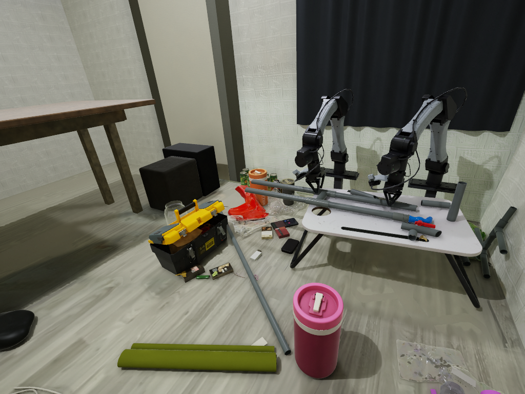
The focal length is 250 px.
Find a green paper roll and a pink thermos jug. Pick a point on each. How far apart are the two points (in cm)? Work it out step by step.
Green paper roll: at (263, 357), depth ≈ 76.3 cm
Pink thermos jug: at (314, 359), depth ≈ 68.7 cm
Difference in the image plane ≈ 14.6 cm
Depth difference = 76.3 − 68.7 = 7.6 cm
Distance = √(difference in the image plane² + depth difference²) = √(14.6² + 7.6²) = 16.5 cm
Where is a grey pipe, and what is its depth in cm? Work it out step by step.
Position in the image: (453, 207)
Edges: (450, 221), (463, 181)
Span in pixels = √((463 − 450)² + (221 − 181)²) = 42 px
Physical span ≈ 15.6 cm
Distance = focal length × physical span ÷ span in pixels = 250 × 15.6 ÷ 42 = 92.9 cm
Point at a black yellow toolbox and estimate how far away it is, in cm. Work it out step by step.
Position in the image: (206, 247)
Edges: (157, 259), (223, 206)
Span in pixels = √((223 − 157)² + (259 − 206)²) = 85 px
Physical span ≈ 38.9 cm
Distance = focal length × physical span ÷ span in pixels = 250 × 38.9 ÷ 85 = 114.4 cm
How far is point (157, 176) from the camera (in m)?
1.572
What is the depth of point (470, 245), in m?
0.832
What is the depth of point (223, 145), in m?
2.017
